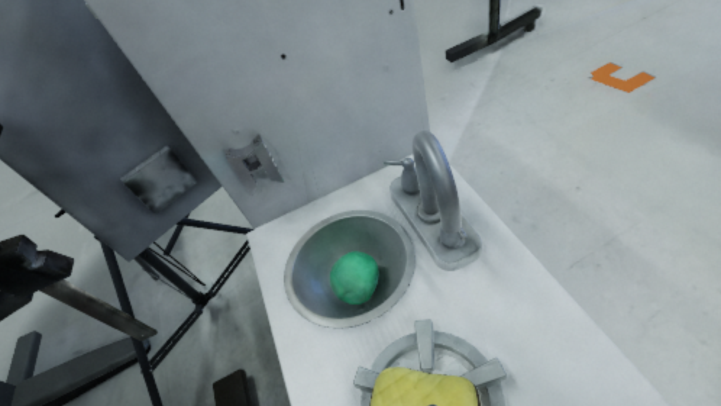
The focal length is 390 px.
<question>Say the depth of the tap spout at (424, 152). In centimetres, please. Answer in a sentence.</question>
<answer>The tap spout at (424, 152) appears at a camera distance of 34.4 centimeters.</answer>
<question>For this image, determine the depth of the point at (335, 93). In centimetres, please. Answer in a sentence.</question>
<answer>The point at (335, 93) is at a depth of 46.7 centimeters.</answer>
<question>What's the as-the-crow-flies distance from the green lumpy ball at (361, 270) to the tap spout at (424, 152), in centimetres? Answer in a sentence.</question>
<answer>Measured point to point, the green lumpy ball at (361, 270) and the tap spout at (424, 152) are 19.7 centimeters apart.</answer>
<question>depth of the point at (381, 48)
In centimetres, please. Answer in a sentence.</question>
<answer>The point at (381, 48) is at a depth of 45.2 centimeters.</answer>
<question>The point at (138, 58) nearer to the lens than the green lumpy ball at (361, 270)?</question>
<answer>Yes.</answer>
